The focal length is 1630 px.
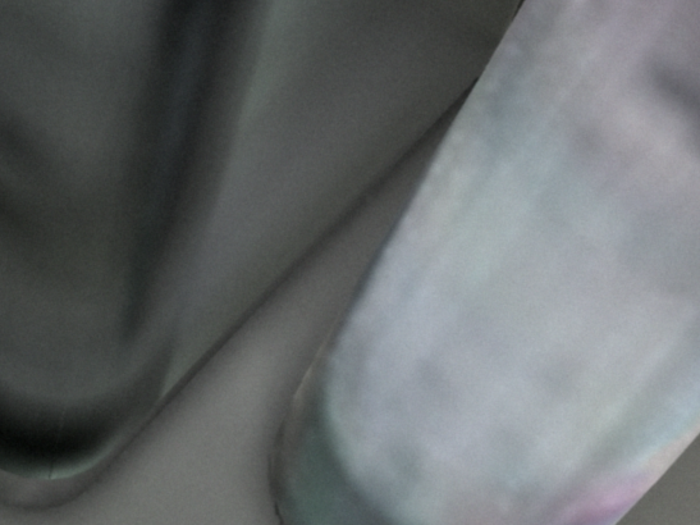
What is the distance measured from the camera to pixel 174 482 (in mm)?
327

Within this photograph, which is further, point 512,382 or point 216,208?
point 216,208

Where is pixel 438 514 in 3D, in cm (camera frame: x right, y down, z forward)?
(1.6, 4.5, 29.2)

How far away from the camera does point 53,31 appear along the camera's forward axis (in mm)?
231

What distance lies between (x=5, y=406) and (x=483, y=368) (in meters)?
0.085

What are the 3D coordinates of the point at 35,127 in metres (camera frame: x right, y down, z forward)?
(-0.047, -0.020, 0.244)

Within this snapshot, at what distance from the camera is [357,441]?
0.976ft

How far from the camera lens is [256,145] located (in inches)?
11.34

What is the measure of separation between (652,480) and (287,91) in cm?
9.6

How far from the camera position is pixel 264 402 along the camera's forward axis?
0.348m

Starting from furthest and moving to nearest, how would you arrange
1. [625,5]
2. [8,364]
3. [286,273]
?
[286,273], [8,364], [625,5]

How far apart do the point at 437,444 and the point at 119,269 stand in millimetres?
63

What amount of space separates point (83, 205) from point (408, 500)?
85 mm

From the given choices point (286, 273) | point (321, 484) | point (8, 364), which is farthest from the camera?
point (286, 273)

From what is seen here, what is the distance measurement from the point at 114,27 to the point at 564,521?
12.4cm

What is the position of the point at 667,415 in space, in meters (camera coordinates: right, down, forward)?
(0.052, 0.025, 0.269)

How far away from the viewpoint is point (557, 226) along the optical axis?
24.6 cm

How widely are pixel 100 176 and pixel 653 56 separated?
3.33 inches

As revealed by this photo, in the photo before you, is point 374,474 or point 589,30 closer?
point 589,30

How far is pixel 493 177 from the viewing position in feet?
0.836

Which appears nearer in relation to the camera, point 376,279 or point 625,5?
point 625,5

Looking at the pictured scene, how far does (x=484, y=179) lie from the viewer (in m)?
0.257

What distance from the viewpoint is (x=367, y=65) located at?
0.327m
